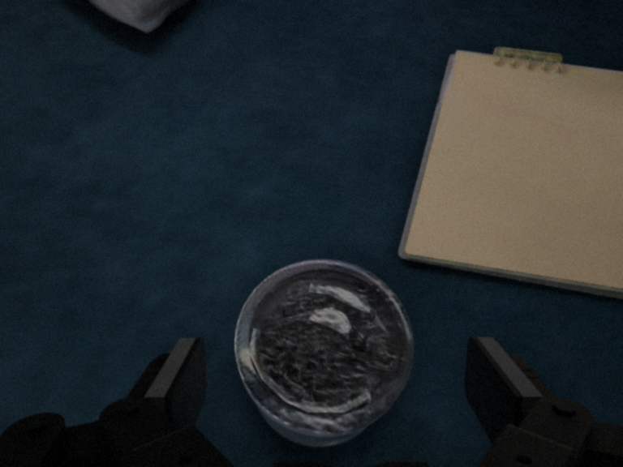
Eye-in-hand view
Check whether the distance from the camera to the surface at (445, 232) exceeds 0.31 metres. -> Nope
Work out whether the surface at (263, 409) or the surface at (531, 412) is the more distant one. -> The surface at (263, 409)
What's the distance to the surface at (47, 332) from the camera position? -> 0.198 metres
